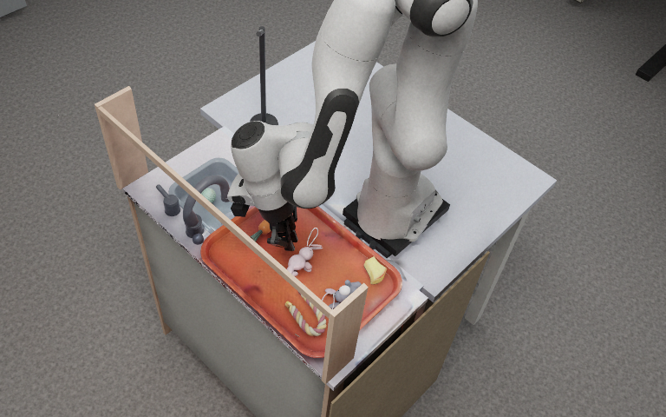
[request] What is the Euclidean distance between the yellow sponge located at column 371, row 267 and the surface at column 294, row 151?
[reply] Around 1.3 feet, point to point.
[request] Which sits in front relative to the camera, the faucet handle located at column 172, row 208 or the surface at column 531, row 117?
[reply] It looks like the faucet handle located at column 172, row 208 is nearer.
[request] i need the depth for the yellow sponge located at column 371, row 267
[reply] It's roughly 5.1 feet from the lens.
[request] If you measured from the camera, would the surface at column 3, row 157 or the surface at column 382, row 94 be closer?
[reply] I'd say the surface at column 382, row 94.
[request] Who's closer to the camera, the surface at column 391, row 256 or the surface at column 33, row 99?
[reply] The closer one is the surface at column 391, row 256.
[request] Which object has the greater depth, the pink plush toy located at column 300, row 261 or the surface at column 294, row 151?
[reply] The pink plush toy located at column 300, row 261 is the more distant one.
[request] So how far is the pink plush toy located at column 300, row 261 from the faucet handle located at column 172, row 208?
[reply] About 1.1 feet apart.
